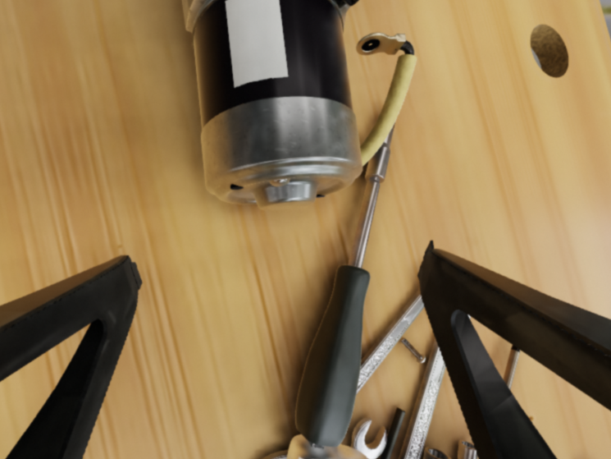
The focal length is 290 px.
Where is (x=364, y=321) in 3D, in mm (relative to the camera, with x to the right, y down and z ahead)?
(35, 56, 180)

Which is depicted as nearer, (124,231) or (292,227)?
(124,231)

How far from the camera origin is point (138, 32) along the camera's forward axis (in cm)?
14.7

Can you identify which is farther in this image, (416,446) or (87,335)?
(416,446)

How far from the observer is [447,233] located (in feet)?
0.694

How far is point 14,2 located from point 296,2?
13.9 centimetres

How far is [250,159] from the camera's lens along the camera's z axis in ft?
0.322

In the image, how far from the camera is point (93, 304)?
6.5 centimetres

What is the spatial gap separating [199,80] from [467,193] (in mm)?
196

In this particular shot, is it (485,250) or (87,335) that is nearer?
(87,335)

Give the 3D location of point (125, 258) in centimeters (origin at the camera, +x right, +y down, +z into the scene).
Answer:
(-5.3, 0.8, 8.1)

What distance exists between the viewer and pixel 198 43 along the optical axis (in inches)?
4.48

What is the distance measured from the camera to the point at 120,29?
0.144 metres

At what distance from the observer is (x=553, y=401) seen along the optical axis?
0.233m

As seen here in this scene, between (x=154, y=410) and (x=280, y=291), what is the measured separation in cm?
8.2

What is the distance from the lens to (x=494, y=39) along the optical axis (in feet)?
0.826

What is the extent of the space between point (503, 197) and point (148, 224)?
0.250 meters
